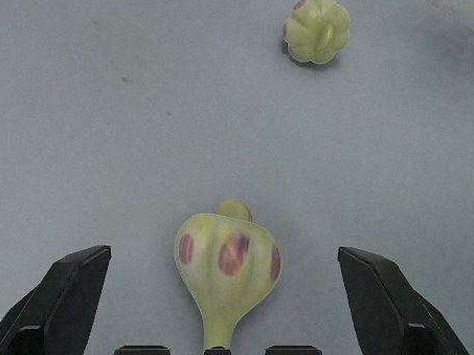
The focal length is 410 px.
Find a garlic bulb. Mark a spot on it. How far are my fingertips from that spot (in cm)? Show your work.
Where the fingertips would meet: pixel (221, 249), depth ≈ 15.2 cm
Garlic bulb: pixel (222, 263), depth ≈ 19.9 cm
Forward = object depth - fingertip depth = 19.9 - 15.2 = 4.7 cm
Right of the fingertips ≈ 0.0 cm
Down from the fingertips ≈ 1.8 cm
Straight-line distance = √(forward² + right² + down²) = √(4.7² + 0.0² + 1.8²) = 5.0 cm
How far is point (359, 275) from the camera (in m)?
0.13
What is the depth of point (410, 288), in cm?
10.9
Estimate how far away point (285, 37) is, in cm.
37.3
